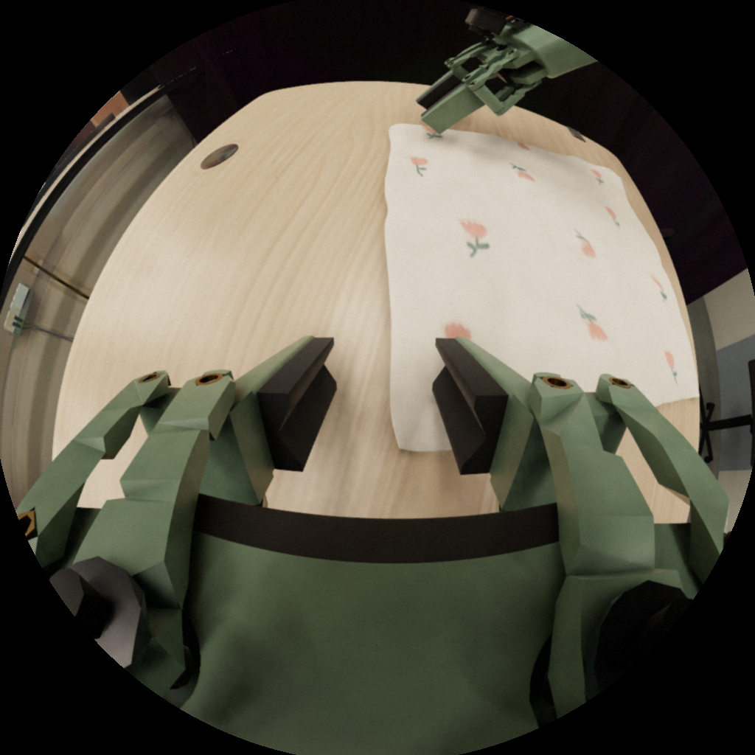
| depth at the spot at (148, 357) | 12.9 cm |
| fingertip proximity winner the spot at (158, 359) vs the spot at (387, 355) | the spot at (387, 355) |
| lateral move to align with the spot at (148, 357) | left: 15.4 cm |
